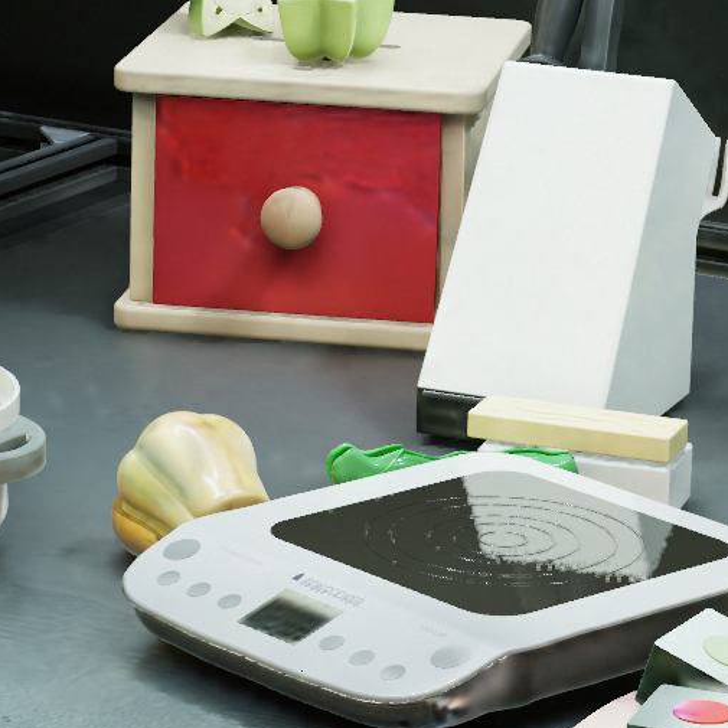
The depth at the white knife holder @ (590, 159) is 1.6 metres.
The depth at point (681, 240) is 1.6 metres.
The depth at point (182, 529) is 1.4 metres.
The depth at point (725, 529) is 1.4 metres.
The depth at point (43, 684) is 1.3 metres.
The depth at point (633, 188) is 1.6 metres.
